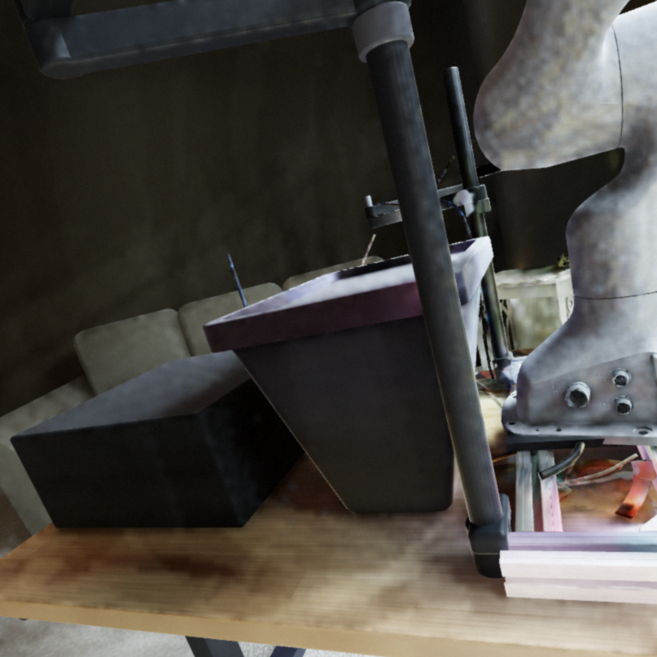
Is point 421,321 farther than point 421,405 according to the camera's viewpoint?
No

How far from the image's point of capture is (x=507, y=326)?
1.86m

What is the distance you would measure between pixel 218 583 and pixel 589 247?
20.15 inches

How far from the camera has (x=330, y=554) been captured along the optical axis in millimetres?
466

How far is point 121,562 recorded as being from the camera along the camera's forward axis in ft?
1.87

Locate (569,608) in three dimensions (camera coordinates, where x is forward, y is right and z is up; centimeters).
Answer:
(32.2, 18.4, -21.4)

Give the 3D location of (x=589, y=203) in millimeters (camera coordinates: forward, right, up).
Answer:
(448, 261, 124)

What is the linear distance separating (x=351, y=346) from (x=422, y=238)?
158 millimetres

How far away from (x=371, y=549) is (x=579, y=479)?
0.743 feet

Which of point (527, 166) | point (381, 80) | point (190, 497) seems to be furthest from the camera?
point (190, 497)

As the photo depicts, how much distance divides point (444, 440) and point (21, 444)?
596mm

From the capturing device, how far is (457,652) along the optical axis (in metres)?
0.33

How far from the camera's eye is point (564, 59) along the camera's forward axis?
377 millimetres

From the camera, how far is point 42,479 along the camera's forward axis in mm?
682

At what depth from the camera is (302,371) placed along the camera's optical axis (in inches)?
19.04

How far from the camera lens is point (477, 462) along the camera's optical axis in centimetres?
35.5

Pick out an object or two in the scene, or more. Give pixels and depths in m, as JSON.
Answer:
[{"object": "black rectangular box", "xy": [225, 449], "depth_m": 0.560}, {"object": "dark tapered bin", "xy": [286, 312], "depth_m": 0.450}]

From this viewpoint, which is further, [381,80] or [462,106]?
[462,106]
